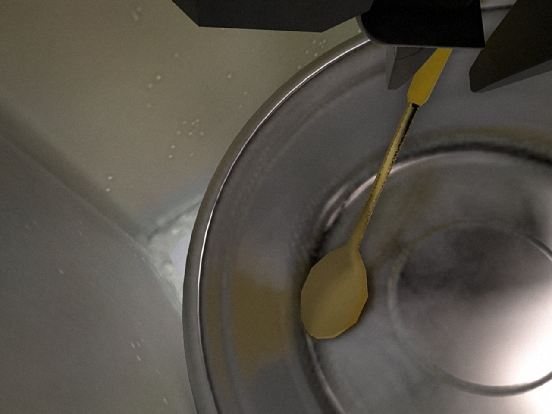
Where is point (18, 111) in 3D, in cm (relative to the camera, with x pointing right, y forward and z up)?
(-9.3, 14.9, 3.4)

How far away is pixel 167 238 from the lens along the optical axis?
249 mm

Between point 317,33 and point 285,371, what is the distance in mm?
163

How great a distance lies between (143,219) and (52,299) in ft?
0.420

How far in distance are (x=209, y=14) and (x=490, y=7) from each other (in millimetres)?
151

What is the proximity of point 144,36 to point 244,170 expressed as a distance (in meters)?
0.066

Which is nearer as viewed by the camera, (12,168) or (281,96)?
(12,168)

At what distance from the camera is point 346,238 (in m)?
0.226

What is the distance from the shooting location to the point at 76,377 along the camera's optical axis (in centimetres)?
9.1

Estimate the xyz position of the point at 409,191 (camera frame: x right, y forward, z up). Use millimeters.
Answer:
(73, 228, 9)

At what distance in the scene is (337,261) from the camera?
20.3 cm

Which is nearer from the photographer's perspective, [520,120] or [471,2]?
[471,2]

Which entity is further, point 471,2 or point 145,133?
point 145,133

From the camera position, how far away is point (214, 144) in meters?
0.220

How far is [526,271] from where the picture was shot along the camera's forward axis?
193 mm

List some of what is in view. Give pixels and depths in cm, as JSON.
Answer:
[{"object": "yellow spoon", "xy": [341, 277], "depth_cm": 20.3}]

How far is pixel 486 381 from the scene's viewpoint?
0.179m

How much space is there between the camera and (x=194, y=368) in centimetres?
14.6
